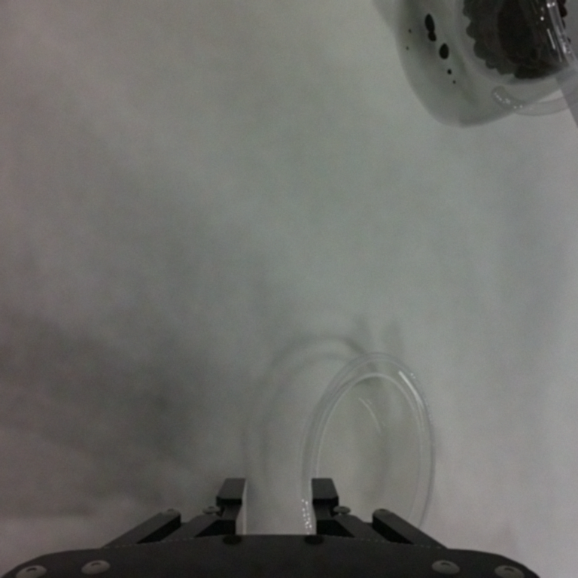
1. Tell me if the surface at (433, 308) is farther away than the surface at (515, 147).
No
2. Not the pixel distance, the real one: how far is the surface at (515, 147) from the surface at (381, 135)? Reply in plain English.
That's roughly 20 centimetres.
3. Looking at this photo, what's the depth of the surface at (381, 135)? Reply in plain English.
26 centimetres, roughly.
